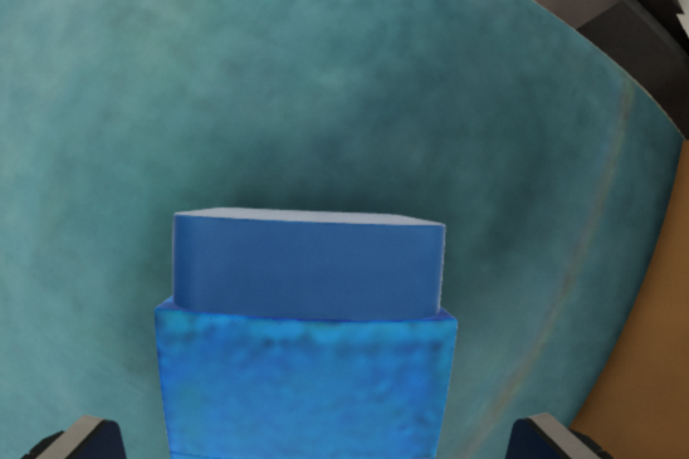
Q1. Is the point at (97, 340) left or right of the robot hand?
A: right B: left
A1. B

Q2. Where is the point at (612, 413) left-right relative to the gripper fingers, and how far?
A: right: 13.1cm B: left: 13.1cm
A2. A

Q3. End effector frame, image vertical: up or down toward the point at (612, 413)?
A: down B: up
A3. A

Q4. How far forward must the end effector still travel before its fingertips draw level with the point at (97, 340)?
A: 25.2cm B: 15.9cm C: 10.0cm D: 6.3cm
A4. D

